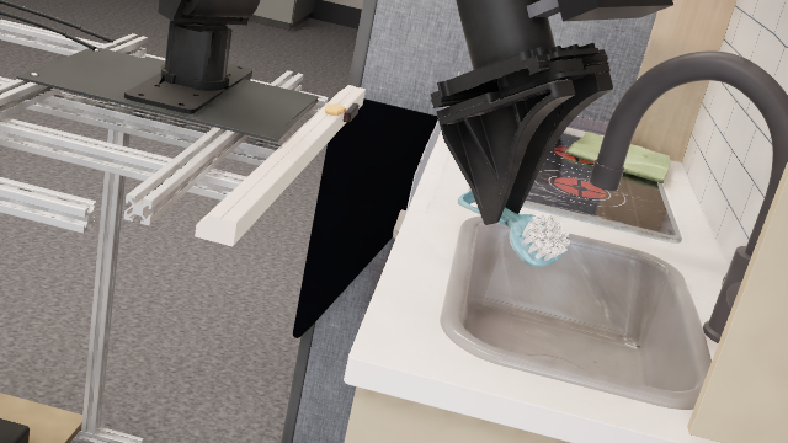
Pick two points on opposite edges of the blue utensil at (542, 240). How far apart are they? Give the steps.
Physical span: about 4.0 cm
Opposite edges: (509, 235), (568, 245)
Apparent span = sqrt((568 - 509)^2 + (245 - 235)^2) = 60 px
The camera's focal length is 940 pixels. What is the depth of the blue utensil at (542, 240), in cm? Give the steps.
Distance from the camera = focal length * physical span / apparent span = 940 * 4.0 / 60 = 62.7 cm
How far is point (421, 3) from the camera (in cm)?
120.3
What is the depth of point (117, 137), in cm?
116.4
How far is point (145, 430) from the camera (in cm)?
147.4
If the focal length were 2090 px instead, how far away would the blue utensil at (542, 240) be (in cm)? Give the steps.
Distance from the camera = focal length * physical span / apparent span = 2090 * 4.0 / 60 = 139.3 cm
